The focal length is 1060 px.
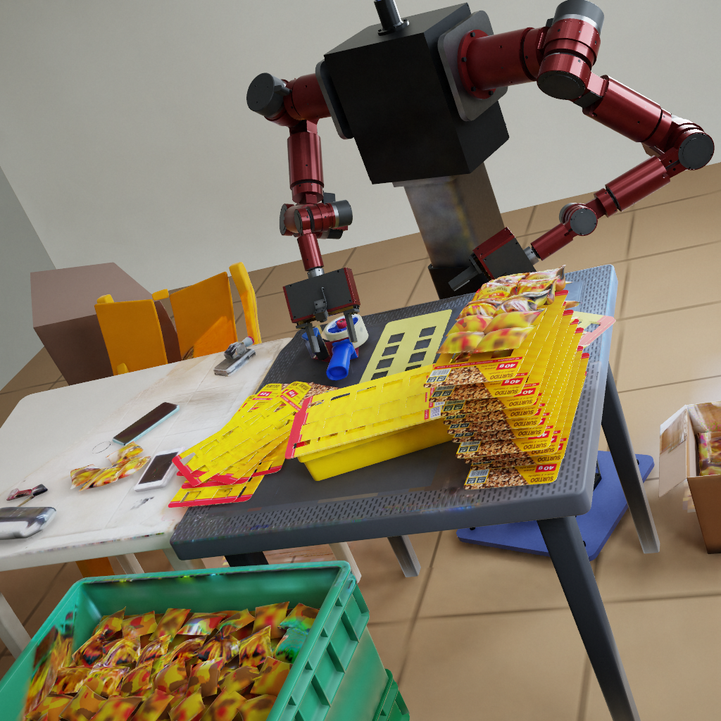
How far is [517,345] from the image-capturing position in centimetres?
169.2

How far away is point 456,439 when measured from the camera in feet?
5.802

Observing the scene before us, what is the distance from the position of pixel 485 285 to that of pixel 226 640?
0.776 meters

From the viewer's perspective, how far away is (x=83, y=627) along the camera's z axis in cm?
200.7

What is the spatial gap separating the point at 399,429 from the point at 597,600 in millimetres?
462

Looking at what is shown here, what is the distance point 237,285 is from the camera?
282.4 cm

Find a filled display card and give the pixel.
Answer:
[510, 301]

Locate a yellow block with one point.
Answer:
[351, 458]

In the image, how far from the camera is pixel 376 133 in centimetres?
237.9

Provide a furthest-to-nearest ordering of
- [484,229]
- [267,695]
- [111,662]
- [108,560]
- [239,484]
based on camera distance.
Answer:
[108,560] → [484,229] → [239,484] → [111,662] → [267,695]

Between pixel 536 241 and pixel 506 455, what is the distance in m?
0.540

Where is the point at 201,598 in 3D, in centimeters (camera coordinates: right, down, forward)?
(-29.1, 43.4, 192.4)

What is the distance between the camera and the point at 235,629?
1.807 metres

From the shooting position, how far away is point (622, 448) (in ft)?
7.992

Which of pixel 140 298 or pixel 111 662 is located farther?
pixel 140 298

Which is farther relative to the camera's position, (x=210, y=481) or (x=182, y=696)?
(x=210, y=481)

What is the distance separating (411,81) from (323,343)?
607 mm

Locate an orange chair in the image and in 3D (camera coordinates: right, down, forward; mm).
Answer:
(214,329), at (-408, -86, 2951)

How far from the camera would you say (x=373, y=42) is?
7.395 feet

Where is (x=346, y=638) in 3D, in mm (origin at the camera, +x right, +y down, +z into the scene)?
(-24, 458, 1741)
